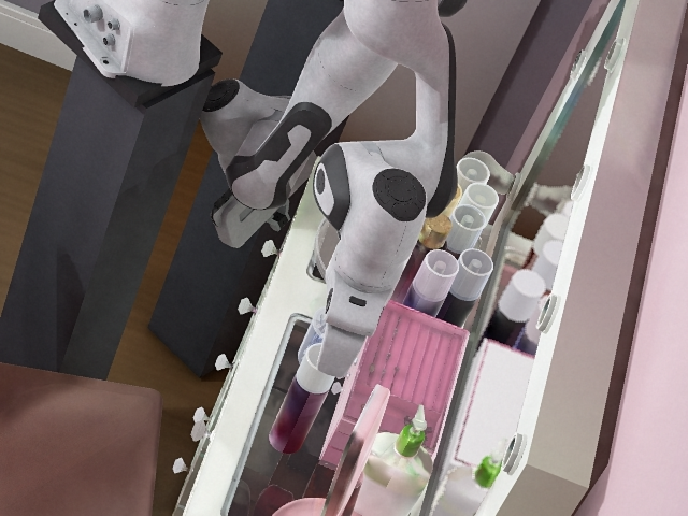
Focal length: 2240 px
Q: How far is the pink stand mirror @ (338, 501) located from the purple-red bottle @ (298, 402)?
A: Approximately 0.24 m
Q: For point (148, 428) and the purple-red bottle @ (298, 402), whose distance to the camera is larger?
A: Point (148, 428)
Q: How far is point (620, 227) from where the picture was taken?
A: Approximately 2.52 m
